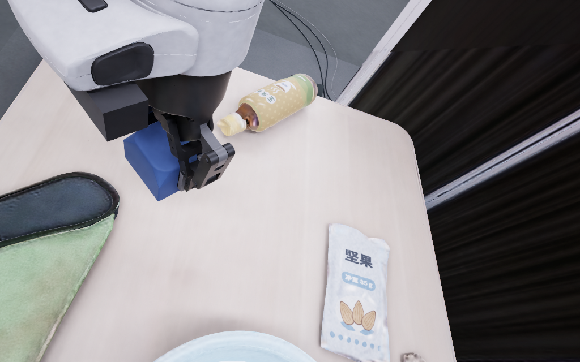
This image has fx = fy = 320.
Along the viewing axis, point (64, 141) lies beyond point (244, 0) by 10.2 in.
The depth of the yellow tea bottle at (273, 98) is 20.9 in.
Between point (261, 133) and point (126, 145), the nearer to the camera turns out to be point (126, 145).
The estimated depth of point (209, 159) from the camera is 9.8 in.
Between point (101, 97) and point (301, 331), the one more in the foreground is point (101, 97).
